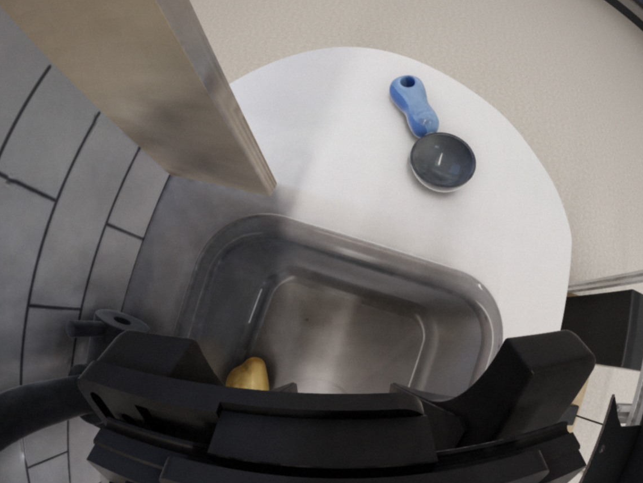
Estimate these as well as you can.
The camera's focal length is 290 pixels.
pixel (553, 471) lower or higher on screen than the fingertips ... Lower.
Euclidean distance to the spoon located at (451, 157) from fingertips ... 14.5 cm.
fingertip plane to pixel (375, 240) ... 3.9 cm.
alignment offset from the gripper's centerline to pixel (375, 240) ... 1.6 cm right, 7.2 cm up.
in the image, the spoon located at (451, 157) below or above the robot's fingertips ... Above.
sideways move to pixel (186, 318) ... 8.5 cm left.
